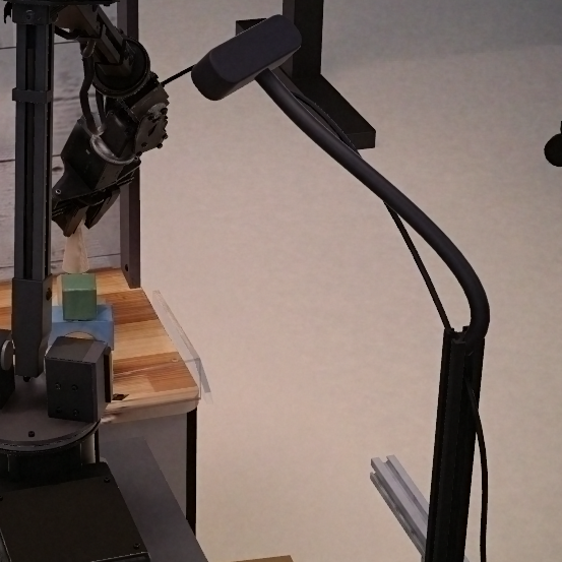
depth of the green block at <74, 285>
1) 272 centimeters 2) 145 centimeters
2
Teleop here, how wide is the green block at <74, 285> so I can set the jaws?
3 centimeters
